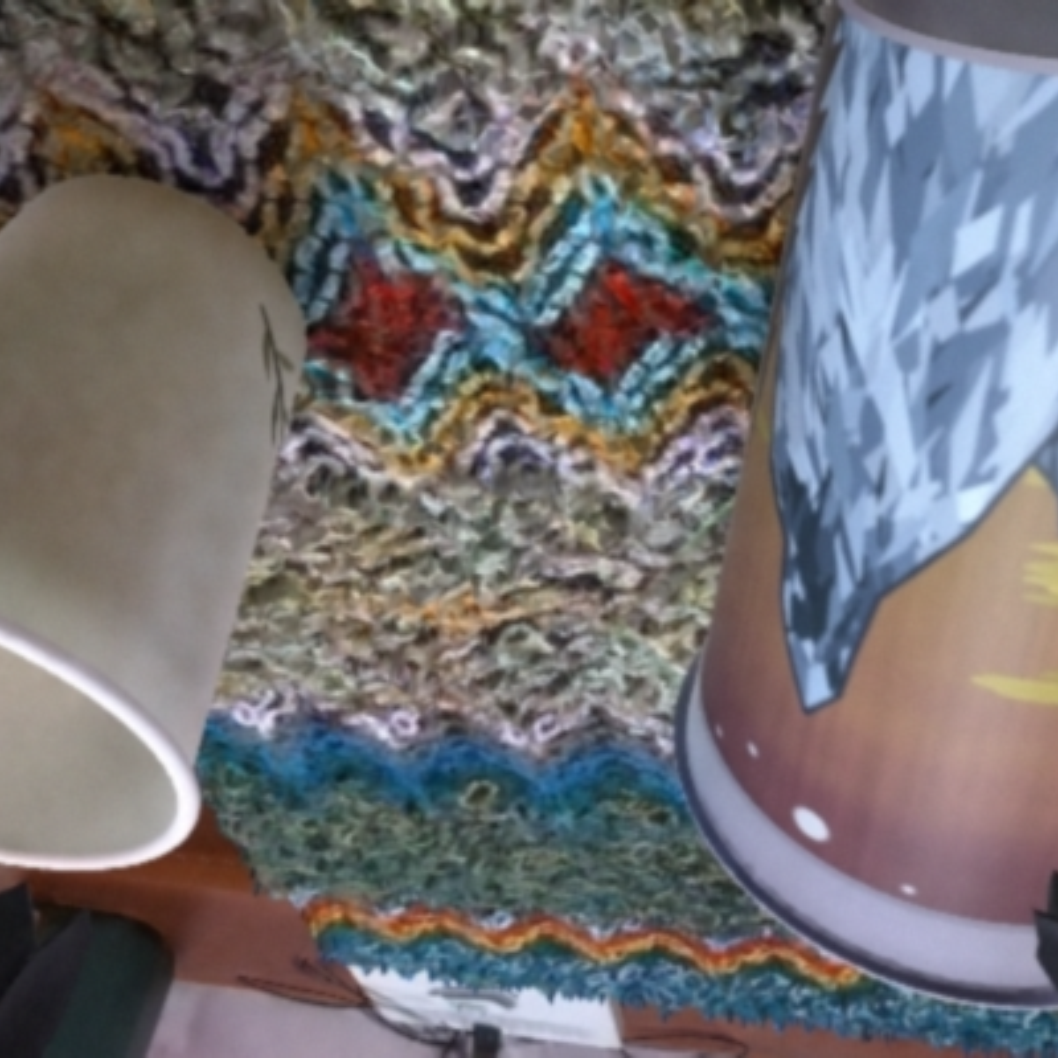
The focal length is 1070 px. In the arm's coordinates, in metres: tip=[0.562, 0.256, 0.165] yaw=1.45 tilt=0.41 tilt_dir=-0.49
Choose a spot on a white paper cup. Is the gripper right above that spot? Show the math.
White paper cup: at (75, 617)
Going straight down, the gripper lands at: (643, 190)
Error right in the image ~ -0.056 m
Error up in the image ~ -0.008 m
Image right, in the arm's axes = (cos(yaw), sin(yaw)) = (cos(1.45), sin(1.45)) = (0.121, 0.993)
Image up, in the arm's axes = (-sin(yaw), cos(yaw)) = (-0.993, 0.121)
Move = error right * image right + error up * image up = -0.056 * (0.121, 0.993) + (-0.008) * (-0.993, 0.121) = (0.001, -0.057) m
Target = tip + move = (0.562, 0.256) + (0.001, -0.057) = (0.563, 0.199) m
Distance to move = sqrt(0.001**2 + (-0.057)**2) = 0.057 m
Lined up (within 0.02 m)? 0.057 >= 0.02, so no
